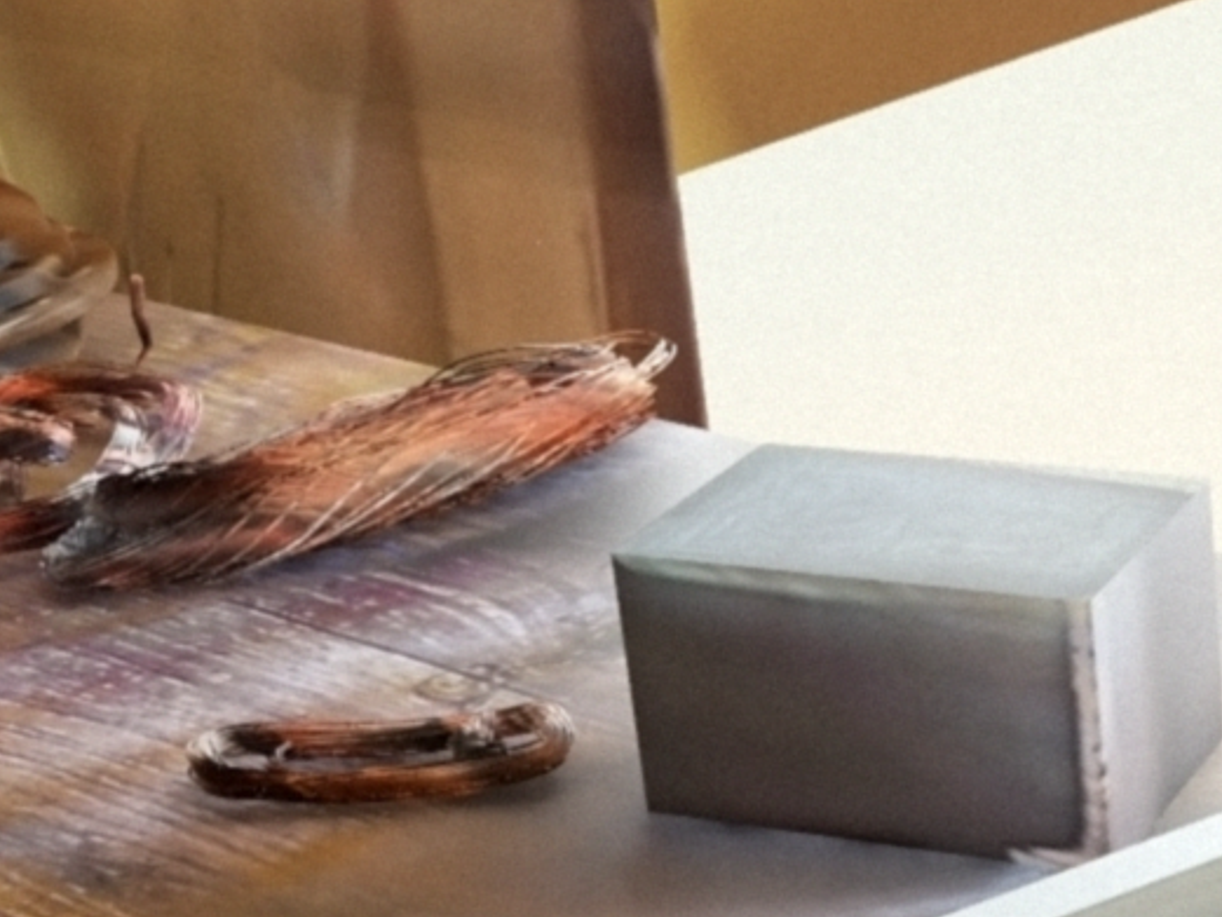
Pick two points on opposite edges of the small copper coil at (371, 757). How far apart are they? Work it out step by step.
Actual size: about 10.3 cm
Edge pixels: (187, 772), (574, 741)
Size in pixels = sqrt((574 - 187)^2 + (772 - 741)^2) = 388 px
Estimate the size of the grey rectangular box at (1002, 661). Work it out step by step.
Actual size: about 15.1 cm
Edge pixels: (621, 632), (1221, 679)
Size in pixels = sqrt((1221 - 621)^2 + (679 - 632)^2) = 602 px
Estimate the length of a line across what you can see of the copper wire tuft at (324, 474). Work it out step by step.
Actual size: about 19.8 cm
Edge pixels: (44, 555), (644, 383)
Size in pixels = sqrt((644 - 44)^2 + (555 - 383)^2) = 624 px
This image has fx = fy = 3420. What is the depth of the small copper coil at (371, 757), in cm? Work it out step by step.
Distance from the camera = focal length * actual size / size in pixels = 3420 * 10.3 / 388 = 90.8 cm
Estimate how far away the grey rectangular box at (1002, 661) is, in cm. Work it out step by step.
Distance from the camera = focal length * actual size / size in pixels = 3420 * 15.1 / 602 = 85.8 cm
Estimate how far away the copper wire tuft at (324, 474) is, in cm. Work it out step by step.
Distance from the camera = focal length * actual size / size in pixels = 3420 * 19.8 / 624 = 108.5 cm
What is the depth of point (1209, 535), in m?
0.86
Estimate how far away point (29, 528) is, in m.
1.06
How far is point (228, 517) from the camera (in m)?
1.04
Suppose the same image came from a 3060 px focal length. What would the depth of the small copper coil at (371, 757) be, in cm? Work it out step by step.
Distance from the camera = focal length * actual size / size in pixels = 3060 * 10.3 / 388 = 81.2 cm
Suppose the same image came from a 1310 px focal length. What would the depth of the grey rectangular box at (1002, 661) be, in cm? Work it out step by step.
Distance from the camera = focal length * actual size / size in pixels = 1310 * 15.1 / 602 = 32.9 cm
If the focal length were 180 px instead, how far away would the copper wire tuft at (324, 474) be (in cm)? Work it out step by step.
Distance from the camera = focal length * actual size / size in pixels = 180 * 19.8 / 624 = 5.7 cm
